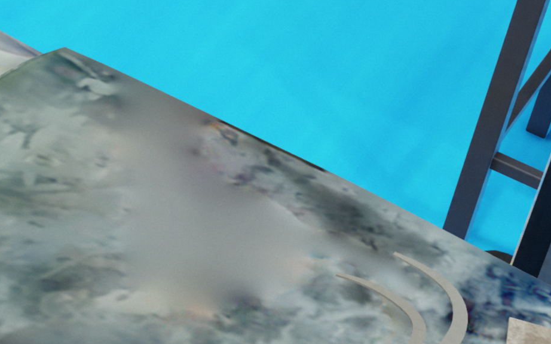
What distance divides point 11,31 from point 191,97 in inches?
9.83

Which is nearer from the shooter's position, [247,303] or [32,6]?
[247,303]

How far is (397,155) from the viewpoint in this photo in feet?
6.54

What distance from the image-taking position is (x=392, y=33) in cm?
220.8

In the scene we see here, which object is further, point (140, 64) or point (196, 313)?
point (140, 64)

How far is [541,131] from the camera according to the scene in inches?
81.54

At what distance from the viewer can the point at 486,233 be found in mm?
1906

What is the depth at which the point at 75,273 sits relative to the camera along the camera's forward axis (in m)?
0.61

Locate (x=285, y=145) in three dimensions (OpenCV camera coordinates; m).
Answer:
(0.013, -0.033, 1.968)

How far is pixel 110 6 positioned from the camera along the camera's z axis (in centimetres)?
213.3

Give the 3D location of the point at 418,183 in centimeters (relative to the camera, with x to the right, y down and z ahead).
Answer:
(17.4, 1.4, 195.7)

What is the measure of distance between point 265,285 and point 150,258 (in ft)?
0.15

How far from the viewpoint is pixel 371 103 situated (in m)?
2.07

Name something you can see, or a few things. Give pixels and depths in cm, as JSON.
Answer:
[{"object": "curved trimmings", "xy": [458, 325], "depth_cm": 62.5}]

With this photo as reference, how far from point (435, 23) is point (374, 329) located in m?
1.66

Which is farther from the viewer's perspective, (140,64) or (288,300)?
(140,64)

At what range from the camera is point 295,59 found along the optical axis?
211.6 centimetres

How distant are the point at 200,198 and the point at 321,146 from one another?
1.32m
